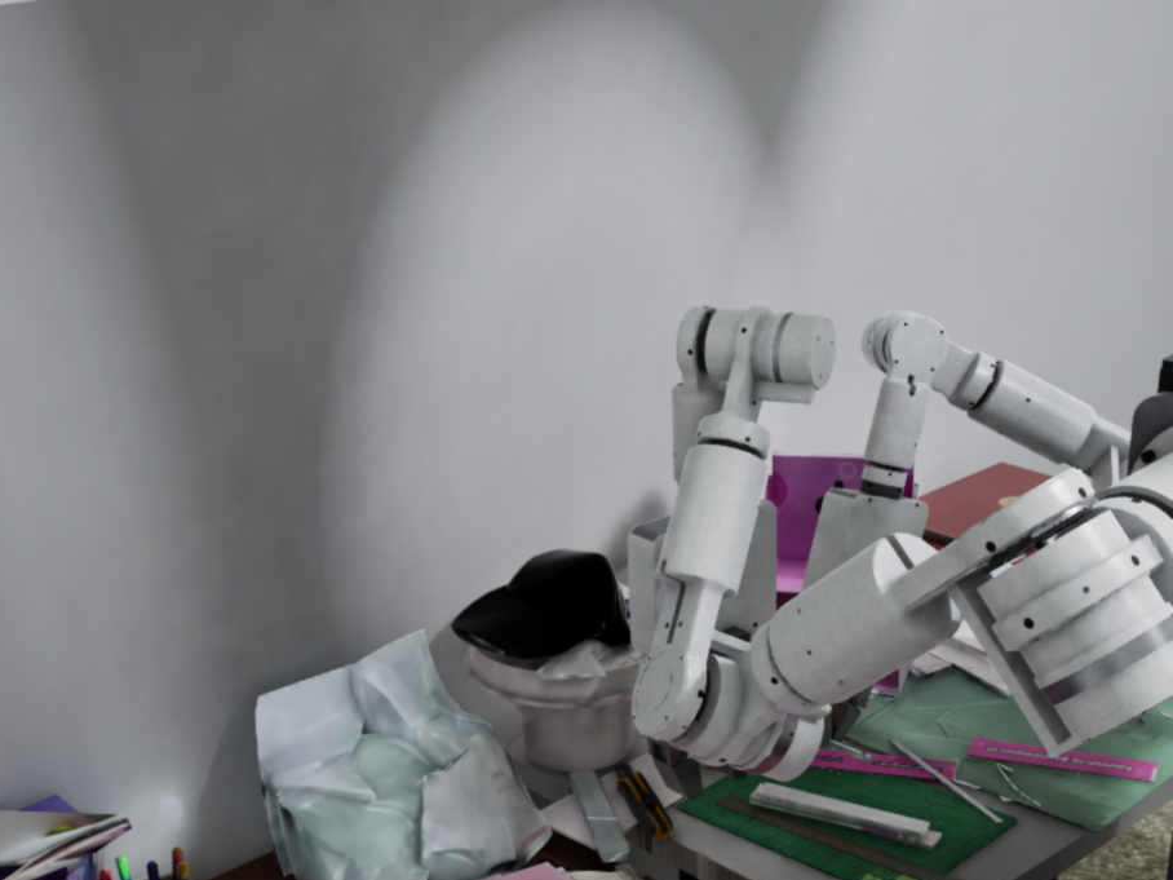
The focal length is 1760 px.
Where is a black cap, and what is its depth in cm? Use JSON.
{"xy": [592, 609], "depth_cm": 198.0}
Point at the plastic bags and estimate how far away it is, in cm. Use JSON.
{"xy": [397, 809], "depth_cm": 189.0}
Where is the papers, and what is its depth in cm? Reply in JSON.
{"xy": [75, 839], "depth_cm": 172.3}
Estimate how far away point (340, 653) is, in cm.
205.4
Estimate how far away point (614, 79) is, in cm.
209.5
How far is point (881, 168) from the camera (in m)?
2.50
